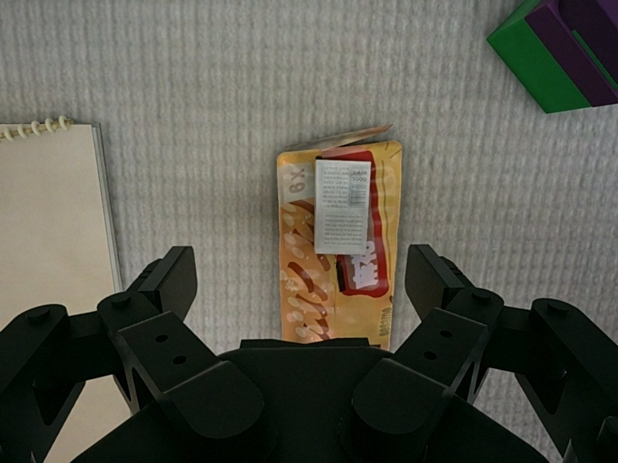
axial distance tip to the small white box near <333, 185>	62 mm.
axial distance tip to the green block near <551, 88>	86 mm.
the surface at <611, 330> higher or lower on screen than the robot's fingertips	Lower.
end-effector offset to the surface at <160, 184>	Left by 90 mm, then up by 10 mm, then forward by 95 mm.
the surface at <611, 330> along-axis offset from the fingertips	82 mm.
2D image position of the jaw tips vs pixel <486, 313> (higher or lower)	Higher.
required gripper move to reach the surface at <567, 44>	Right by 132 mm, then up by 87 mm, then forward by 58 mm.
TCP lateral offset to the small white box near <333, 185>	Right by 19 mm.
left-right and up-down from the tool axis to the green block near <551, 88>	Right by 148 mm, then up by 67 mm.
